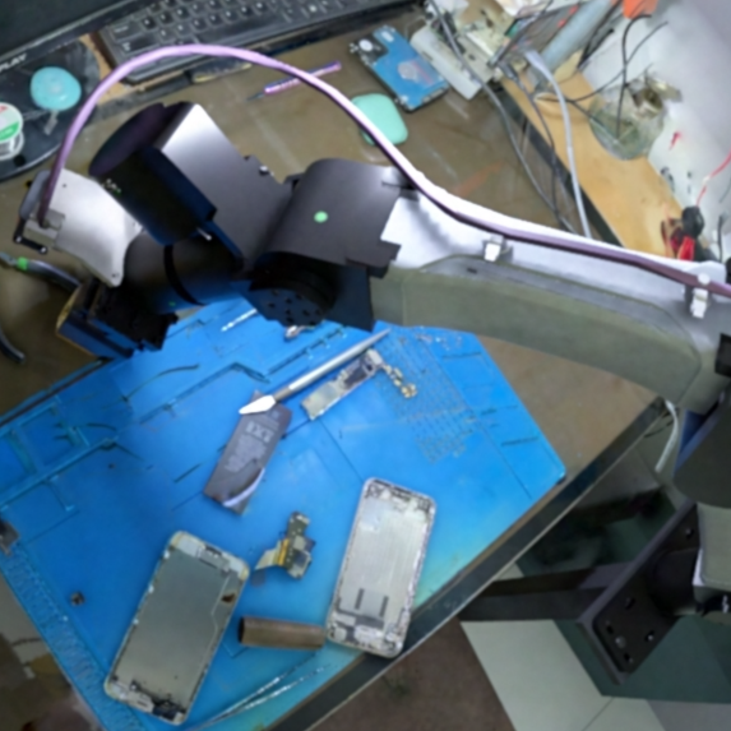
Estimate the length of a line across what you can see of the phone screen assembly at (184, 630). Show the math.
True span ≈ 6.6 cm
Edges: (136, 609), (218, 645)
Span in pixels = √((218 - 136)² + (645 - 609)²) = 90 px
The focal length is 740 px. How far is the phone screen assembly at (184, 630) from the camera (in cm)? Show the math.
Depth = focal length · true span / span in pixels = 740 · 6.6 / 90 = 54.3 cm
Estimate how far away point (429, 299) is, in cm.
35.3
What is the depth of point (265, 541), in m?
0.56
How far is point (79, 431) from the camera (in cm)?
54.1
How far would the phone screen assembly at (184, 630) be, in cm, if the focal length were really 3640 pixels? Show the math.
Depth = focal length · true span / span in pixels = 3640 · 6.6 / 90 = 266.9 cm
